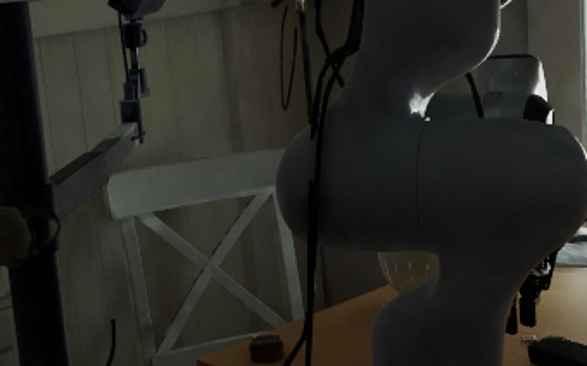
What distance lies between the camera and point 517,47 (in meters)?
2.290

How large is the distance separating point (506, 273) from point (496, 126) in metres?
0.115

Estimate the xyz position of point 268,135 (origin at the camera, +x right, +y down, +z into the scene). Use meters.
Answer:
(-0.059, -0.111, 2.653)

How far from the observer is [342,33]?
103.17 inches

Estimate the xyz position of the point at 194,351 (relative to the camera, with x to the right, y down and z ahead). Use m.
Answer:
(-0.201, 0.342, 2.289)

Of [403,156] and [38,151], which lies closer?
[38,151]

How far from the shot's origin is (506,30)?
229.9 centimetres

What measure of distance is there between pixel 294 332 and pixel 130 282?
591mm

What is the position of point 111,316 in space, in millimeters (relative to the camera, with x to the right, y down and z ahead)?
(-387, 285, 2388)

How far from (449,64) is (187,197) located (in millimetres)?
1416

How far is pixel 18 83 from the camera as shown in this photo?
81.6cm

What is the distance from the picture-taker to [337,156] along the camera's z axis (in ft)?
2.993

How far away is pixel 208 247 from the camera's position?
2.557m

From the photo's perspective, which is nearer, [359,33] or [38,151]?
[38,151]

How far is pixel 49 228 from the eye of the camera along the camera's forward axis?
2.716 ft

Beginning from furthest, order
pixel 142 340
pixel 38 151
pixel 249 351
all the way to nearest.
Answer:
pixel 142 340 → pixel 249 351 → pixel 38 151

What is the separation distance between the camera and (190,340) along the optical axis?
254.9cm

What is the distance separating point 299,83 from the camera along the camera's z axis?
2706mm

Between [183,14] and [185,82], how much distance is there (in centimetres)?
14.6

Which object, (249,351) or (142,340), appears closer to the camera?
(249,351)

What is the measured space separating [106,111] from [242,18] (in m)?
0.422

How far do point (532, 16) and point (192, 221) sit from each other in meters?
0.846

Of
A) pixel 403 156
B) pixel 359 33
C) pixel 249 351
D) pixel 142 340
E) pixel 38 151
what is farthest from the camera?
pixel 142 340
